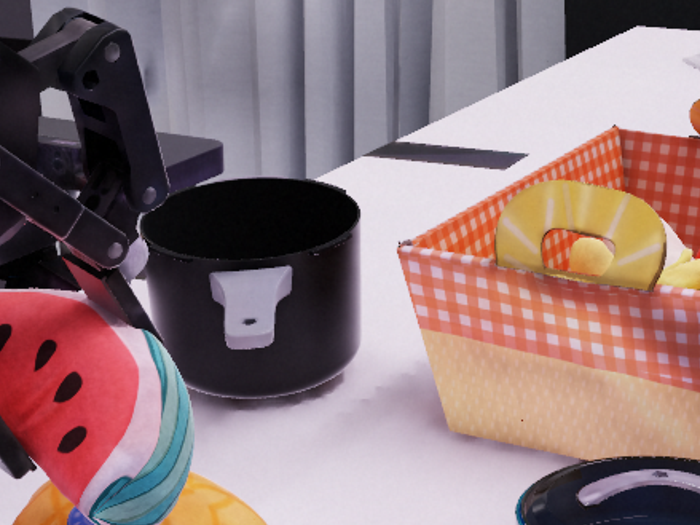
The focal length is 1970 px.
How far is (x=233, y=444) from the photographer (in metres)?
0.947

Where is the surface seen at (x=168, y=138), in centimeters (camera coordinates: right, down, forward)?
(-12.8, -8.7, 138.6)

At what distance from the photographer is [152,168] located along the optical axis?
579mm

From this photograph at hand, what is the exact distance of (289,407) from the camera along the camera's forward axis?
992 mm

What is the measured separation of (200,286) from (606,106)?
726mm

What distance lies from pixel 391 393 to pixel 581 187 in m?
0.185

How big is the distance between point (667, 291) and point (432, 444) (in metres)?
0.154

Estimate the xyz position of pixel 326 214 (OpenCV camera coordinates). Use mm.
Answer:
(-13, -25, 1048)

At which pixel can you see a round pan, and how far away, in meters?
(624,508), 0.784 meters

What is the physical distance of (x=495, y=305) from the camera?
0.900 m

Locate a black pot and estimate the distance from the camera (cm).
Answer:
(224, 265), 95.6 cm

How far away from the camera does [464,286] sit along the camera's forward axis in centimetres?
90.3

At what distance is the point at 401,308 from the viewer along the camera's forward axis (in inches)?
44.76

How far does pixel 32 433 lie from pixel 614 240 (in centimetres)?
35.3

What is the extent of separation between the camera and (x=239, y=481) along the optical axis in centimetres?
90.5

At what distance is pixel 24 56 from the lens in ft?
1.816
